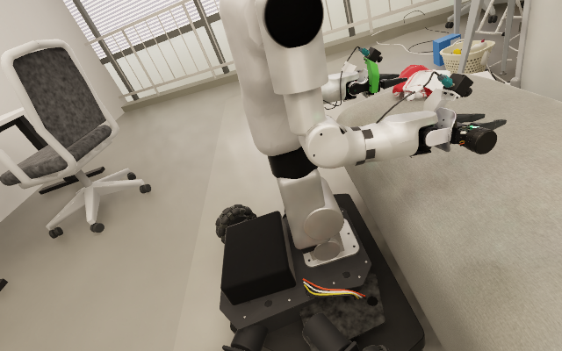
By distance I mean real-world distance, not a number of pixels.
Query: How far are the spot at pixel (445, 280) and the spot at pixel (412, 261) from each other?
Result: Best guess: 11.4 centimeters.
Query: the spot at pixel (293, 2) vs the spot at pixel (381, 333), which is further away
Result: That's the spot at pixel (381, 333).
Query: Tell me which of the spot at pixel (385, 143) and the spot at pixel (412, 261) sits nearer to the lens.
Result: It looks like the spot at pixel (385, 143) is nearer.
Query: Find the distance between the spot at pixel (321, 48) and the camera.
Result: The camera is 41.1 centimeters from the spot at pixel (321, 48).
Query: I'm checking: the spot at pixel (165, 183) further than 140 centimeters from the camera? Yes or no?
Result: Yes.
